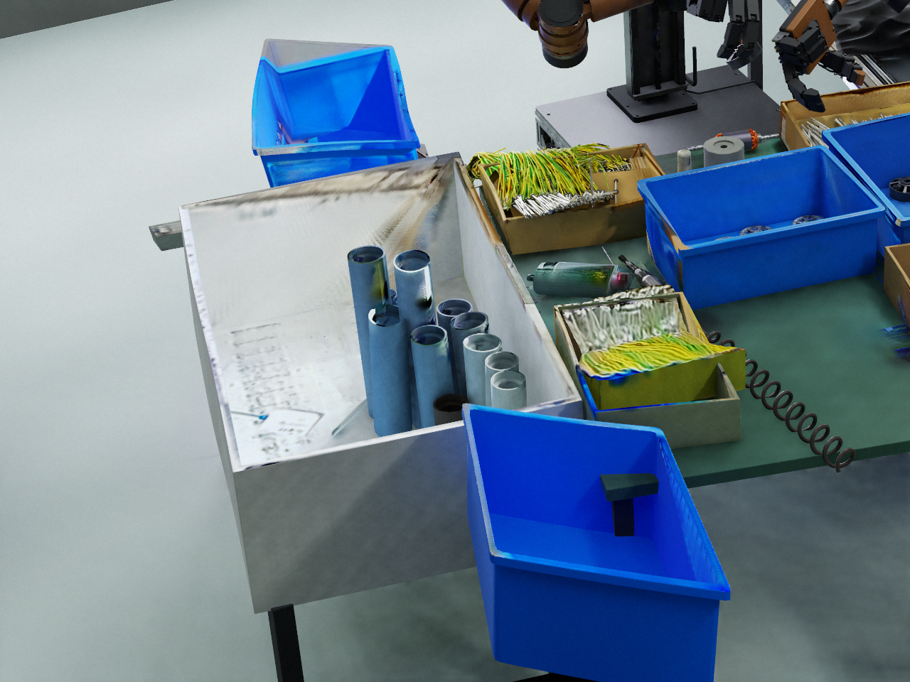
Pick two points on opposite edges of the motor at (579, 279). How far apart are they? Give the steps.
Actual span ≈ 21.4 cm
Edges: (526, 277), (631, 282)
Span in pixels = √((631 - 526)² + (282 - 277)²) = 105 px
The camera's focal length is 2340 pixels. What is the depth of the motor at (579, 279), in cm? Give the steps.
Distance = focal length × actual span / span in pixels = 2340 × 21.4 / 105 = 476.9 cm
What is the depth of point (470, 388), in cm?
451.6
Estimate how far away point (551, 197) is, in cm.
479.4
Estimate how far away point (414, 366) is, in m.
4.54
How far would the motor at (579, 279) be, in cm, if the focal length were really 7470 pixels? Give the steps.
Distance = focal length × actual span / span in pixels = 7470 × 21.4 / 105 = 1522.5 cm
